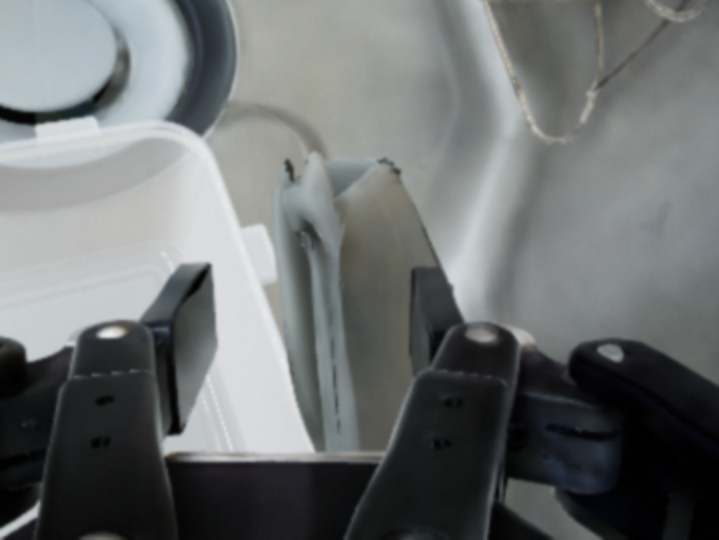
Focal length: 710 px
> I want to know how far the spot at pixel (710, 315) is from the camera. In cm, please.
20
> Would moving the gripper 5 cm in its pointing direction leave it still before the spot at pixel (712, 23)?
Yep.
> Work out how much the end effector should move sideways and vertically to point at the spot at pixel (712, 23). In cm, please. Use signs: + is right and down.
[14, -6]
> What horizontal-and-vertical displacement aligns the gripper with the spot at pixel (710, 315)? In cm, please. Positive means right and down.
[11, 2]
